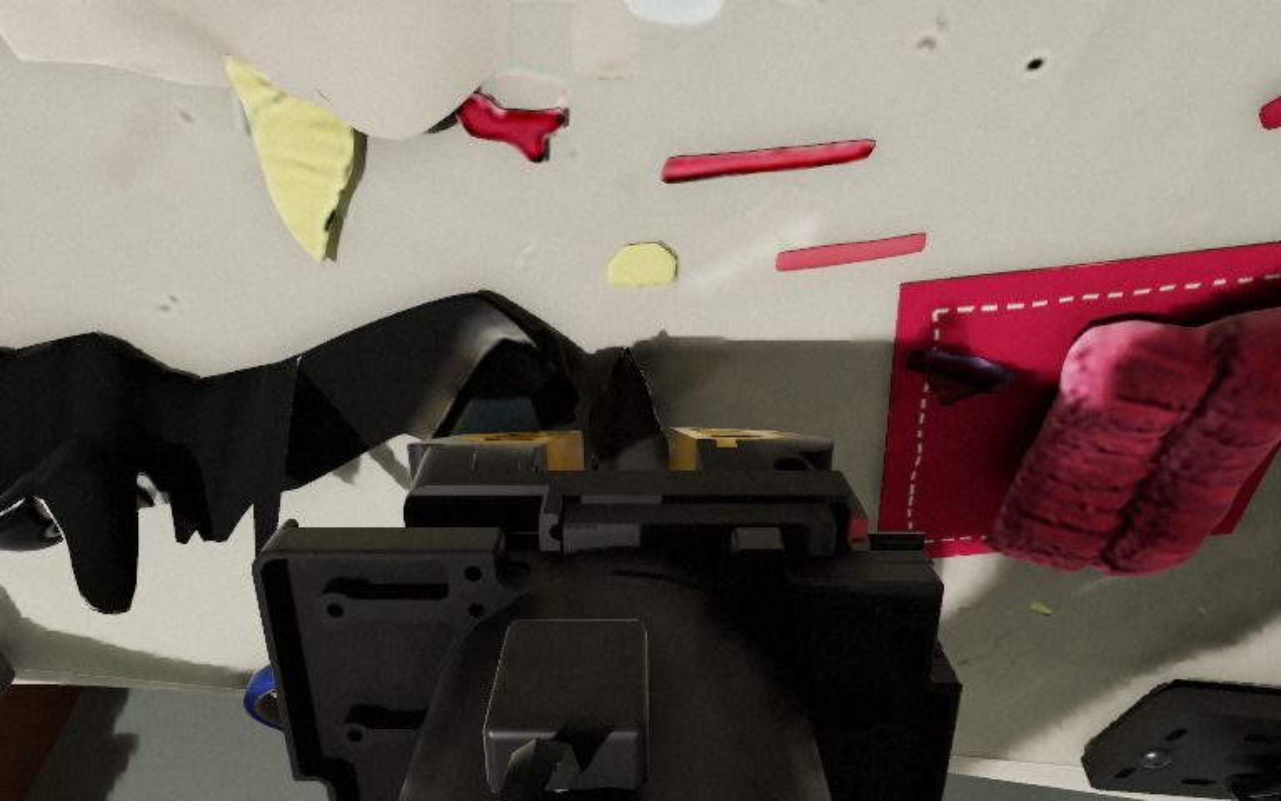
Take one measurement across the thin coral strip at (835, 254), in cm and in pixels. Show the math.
Real size ≈ 3.3 cm
Opposite edges: (775, 262), (925, 243)
Apparent size = sqrt((925 - 775)^2 + (262 - 243)^2) = 151 px
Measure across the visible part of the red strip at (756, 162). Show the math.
Real size ≈ 4.3 cm
Opposite edges: (660, 171), (872, 152)
Apparent size = sqrt((872 - 660)^2 + (171 - 152)^2) = 213 px
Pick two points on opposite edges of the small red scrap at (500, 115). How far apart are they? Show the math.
Real size ≈ 1.7 cm
Opposite edges: (465, 100), (548, 136)
Apparent size = sqrt((548 - 465)^2 + (136 - 100)^2) = 90 px
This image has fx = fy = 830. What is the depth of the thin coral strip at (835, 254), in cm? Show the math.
Depth = focal length * real size / apparent size = 830 * 3.3 / 151 = 18.1 cm
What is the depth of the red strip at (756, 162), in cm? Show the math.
Depth = focal length * real size / apparent size = 830 * 4.3 / 213 = 16.8 cm
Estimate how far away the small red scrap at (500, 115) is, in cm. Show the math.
Depth = focal length * real size / apparent size = 830 * 1.7 / 90 = 15.7 cm
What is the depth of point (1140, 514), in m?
0.216
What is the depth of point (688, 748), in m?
0.087
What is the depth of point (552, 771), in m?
0.064
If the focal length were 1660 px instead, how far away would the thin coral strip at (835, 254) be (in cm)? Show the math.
Depth = focal length * real size / apparent size = 1660 * 3.3 / 151 = 36.3 cm
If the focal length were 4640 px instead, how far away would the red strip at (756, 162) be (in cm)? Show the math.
Depth = focal length * real size / apparent size = 4640 * 4.3 / 213 = 93.7 cm
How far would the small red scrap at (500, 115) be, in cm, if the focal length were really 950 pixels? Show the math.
Depth = focal length * real size / apparent size = 950 * 1.7 / 90 = 17.9 cm
